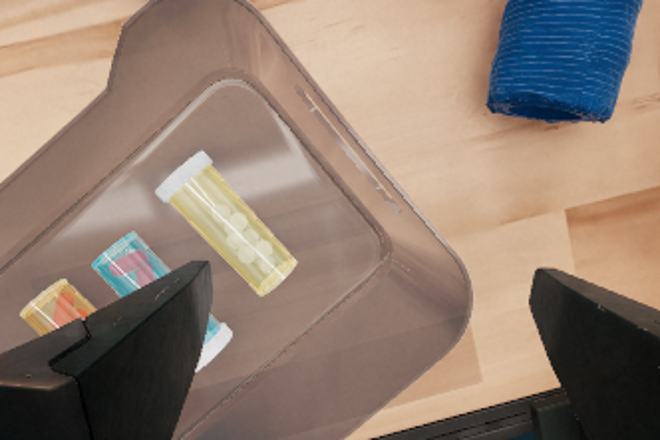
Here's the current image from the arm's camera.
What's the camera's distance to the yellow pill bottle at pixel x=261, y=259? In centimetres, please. 20.5 cm
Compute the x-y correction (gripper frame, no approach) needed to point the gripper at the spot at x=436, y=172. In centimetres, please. right: 4.2 cm, down: 1.1 cm
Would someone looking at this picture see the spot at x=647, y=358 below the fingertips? yes
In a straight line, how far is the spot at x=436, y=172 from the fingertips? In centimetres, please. 13.3 cm
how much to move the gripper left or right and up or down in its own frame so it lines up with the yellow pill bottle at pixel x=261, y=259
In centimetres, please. left: 3.7 cm, down: 3.7 cm
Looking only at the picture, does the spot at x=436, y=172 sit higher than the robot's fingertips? yes
